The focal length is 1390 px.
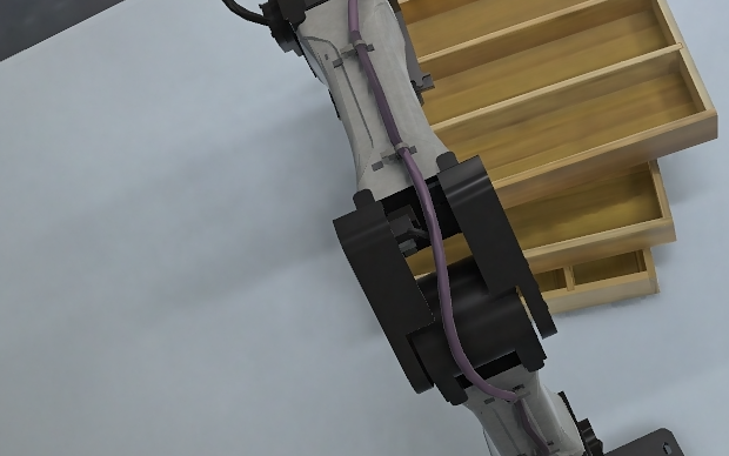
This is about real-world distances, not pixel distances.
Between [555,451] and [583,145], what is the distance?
0.307m

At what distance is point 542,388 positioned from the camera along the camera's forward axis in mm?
898

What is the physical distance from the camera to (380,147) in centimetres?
80.7

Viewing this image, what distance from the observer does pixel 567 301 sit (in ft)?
3.929

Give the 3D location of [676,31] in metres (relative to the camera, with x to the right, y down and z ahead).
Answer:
(0.258, -0.163, 1.140)

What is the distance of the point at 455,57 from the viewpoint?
1188 millimetres

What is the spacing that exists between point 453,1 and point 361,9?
362 millimetres

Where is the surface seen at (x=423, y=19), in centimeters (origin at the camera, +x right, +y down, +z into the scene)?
(5.3, -18.7, 124.3)

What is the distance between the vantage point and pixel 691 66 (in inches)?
44.23

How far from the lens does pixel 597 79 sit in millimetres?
1144

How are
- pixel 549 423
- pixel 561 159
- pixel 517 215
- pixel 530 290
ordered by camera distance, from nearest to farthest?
1. pixel 530 290
2. pixel 549 423
3. pixel 561 159
4. pixel 517 215

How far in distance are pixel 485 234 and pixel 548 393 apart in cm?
24.3

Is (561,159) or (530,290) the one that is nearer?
(530,290)

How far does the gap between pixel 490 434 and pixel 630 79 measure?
0.380 m

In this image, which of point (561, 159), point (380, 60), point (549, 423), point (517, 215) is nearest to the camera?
point (380, 60)

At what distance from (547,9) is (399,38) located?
352 mm

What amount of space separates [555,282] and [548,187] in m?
0.124

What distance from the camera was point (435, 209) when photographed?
0.791 m

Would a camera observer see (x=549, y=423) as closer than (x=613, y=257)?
Yes

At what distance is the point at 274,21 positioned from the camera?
3.054ft

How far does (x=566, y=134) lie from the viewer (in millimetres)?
1162

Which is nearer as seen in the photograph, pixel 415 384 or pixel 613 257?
pixel 415 384

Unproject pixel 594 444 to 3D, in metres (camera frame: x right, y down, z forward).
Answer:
(0.169, 0.159, 1.026)
